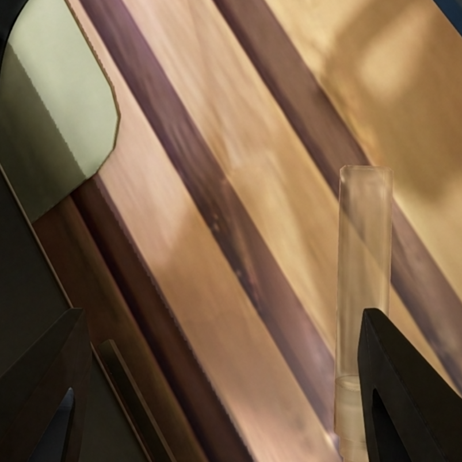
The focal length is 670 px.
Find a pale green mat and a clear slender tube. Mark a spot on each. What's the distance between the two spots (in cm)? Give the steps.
Pale green mat: pixel (31, 142), depth ≈ 23.4 cm
Clear slender tube: pixel (358, 216), depth ≈ 17.3 cm
Difference across the image ≈ 10.5 cm
Depth difference = 23.4 - 17.3 = 6.1 cm
Straight-line distance = sqrt(difference across the image^2 + depth difference^2) = sqrt(10.5^2 + 6.1^2) = 12.1 cm
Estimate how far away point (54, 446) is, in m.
0.117
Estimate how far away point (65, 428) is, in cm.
11.9
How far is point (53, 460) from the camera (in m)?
0.116
